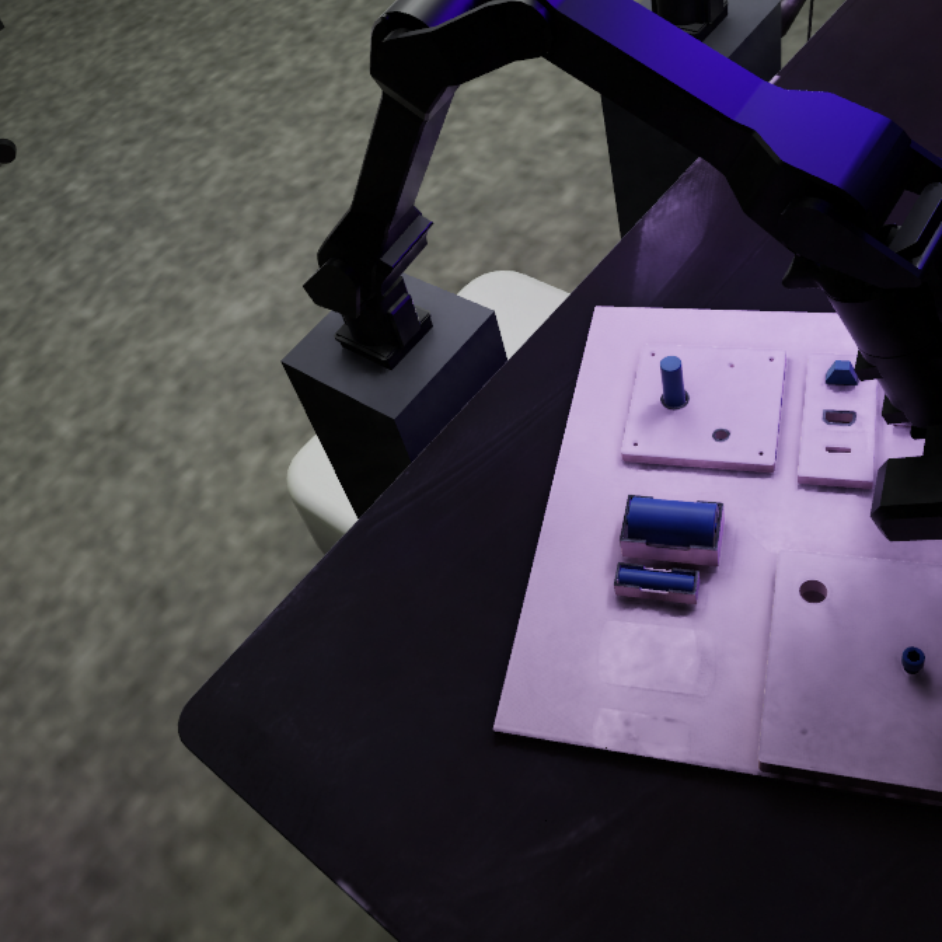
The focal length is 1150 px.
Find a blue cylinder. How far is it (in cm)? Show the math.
Location: (644, 582)
Opposite edges: (619, 577), (693, 585)
Size in the image = √((693 - 619)² + (585 - 577)²) = 74 px
Physical size ≈ 4.9 cm
Depth = focal length × physical size / size in the image = 1150 × 4.9 / 74 = 76.1 cm
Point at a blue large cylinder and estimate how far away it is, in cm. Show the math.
Location: (662, 513)
Opposite edges: (626, 519), (717, 526)
Size in the image = √((717 - 626)² + (526 - 519)²) = 91 px
Physical size ≈ 6.1 cm
Depth = focal length × physical size / size in the image = 1150 × 6.1 / 91 = 77.1 cm
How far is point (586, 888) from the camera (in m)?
0.681
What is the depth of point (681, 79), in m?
0.594
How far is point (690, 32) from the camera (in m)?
1.175
